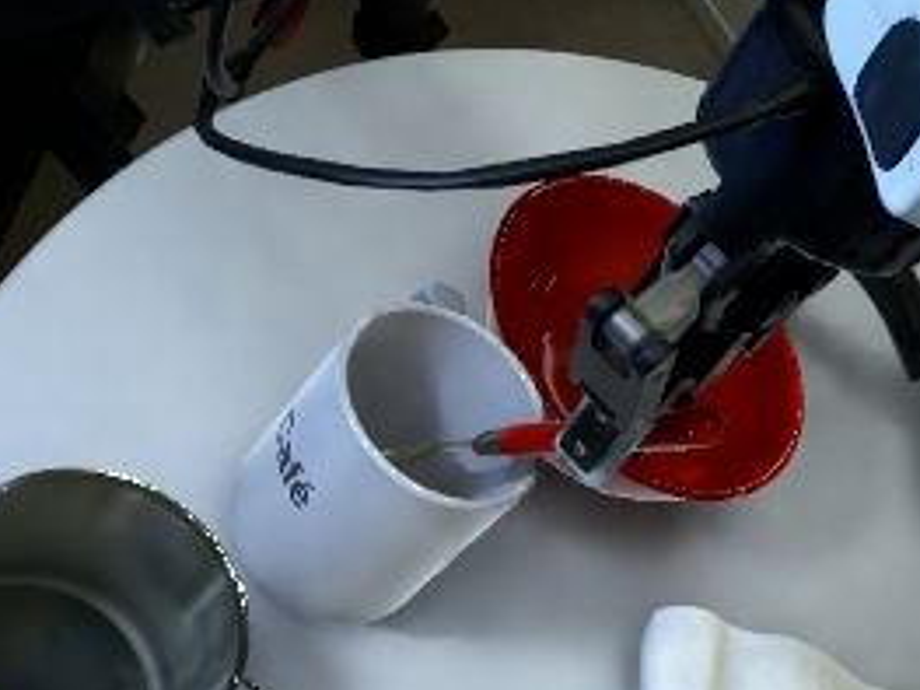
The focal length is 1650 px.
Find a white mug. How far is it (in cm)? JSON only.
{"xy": [334, 562], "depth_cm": 57.9}
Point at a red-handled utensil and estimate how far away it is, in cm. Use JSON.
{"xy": [526, 439], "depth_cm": 54.6}
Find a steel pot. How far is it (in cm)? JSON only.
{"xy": [148, 621], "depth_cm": 56.4}
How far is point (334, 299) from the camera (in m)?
0.69
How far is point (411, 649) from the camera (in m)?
0.63
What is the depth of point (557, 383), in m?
0.73
